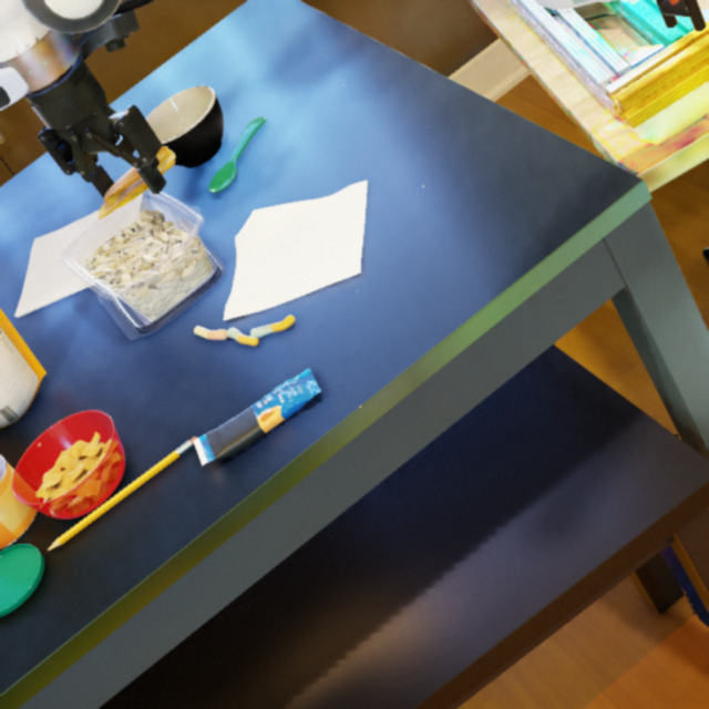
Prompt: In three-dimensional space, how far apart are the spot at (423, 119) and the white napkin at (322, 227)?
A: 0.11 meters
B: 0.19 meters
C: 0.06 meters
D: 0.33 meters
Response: B: 0.19 meters

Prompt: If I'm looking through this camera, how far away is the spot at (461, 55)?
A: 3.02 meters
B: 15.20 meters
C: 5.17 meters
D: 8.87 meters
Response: A: 3.02 meters

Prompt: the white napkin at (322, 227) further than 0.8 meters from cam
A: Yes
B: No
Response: A: Yes

